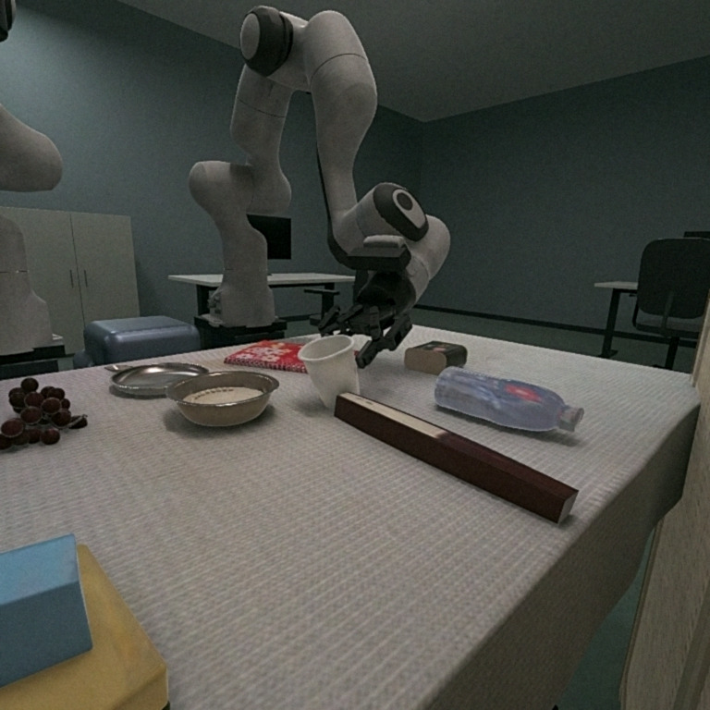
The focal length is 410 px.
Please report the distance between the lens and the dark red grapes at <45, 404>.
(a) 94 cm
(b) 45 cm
(b) 45 cm
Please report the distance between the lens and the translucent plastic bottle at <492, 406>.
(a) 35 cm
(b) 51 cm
(b) 51 cm
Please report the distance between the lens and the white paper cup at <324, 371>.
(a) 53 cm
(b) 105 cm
(a) 53 cm
